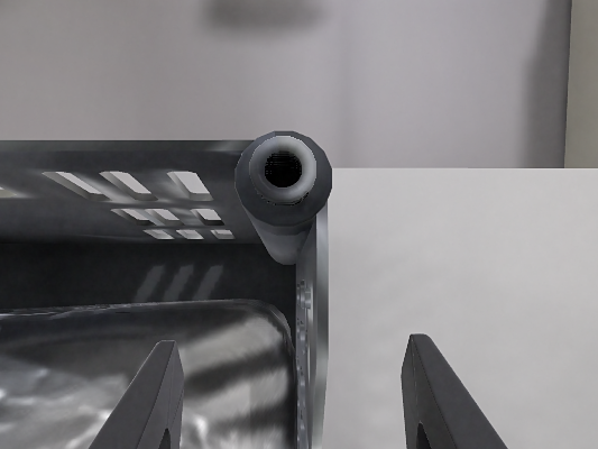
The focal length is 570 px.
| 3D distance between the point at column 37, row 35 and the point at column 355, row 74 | 704 mm |
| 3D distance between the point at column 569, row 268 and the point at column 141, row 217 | 222 mm |
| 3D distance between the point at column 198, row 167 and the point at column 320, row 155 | 33 mm |
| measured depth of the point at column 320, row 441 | 142 mm |
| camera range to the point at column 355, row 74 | 1246 mm |
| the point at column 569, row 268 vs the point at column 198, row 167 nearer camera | the point at column 198, row 167 |
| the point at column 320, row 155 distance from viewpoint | 125 mm |
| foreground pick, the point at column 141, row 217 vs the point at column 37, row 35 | the point at column 141, row 217 |
